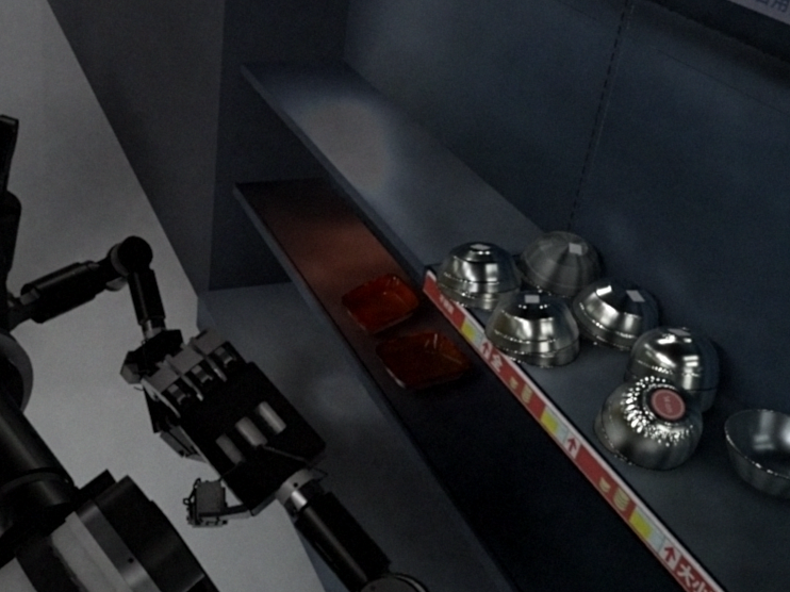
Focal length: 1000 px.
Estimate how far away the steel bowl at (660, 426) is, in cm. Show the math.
Real span ~ 13.6 cm
Opposite edges: (631, 463), (672, 380)
Apparent span = sqrt((672 - 631)**2 + (463 - 380)**2) = 93 px
Distance = focal length * real span / apparent span = 1000 * 13.6 / 93 = 146.2 cm
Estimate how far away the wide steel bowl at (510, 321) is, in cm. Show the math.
Real span ~ 14.5 cm
Opposite edges: (487, 322), (575, 322)
Apparent span = 575 - 487 = 88 px
Distance = focal length * real span / apparent span = 1000 * 14.5 / 88 = 164.8 cm
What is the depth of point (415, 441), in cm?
207.8
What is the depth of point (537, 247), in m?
1.90
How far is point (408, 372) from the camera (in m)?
2.29
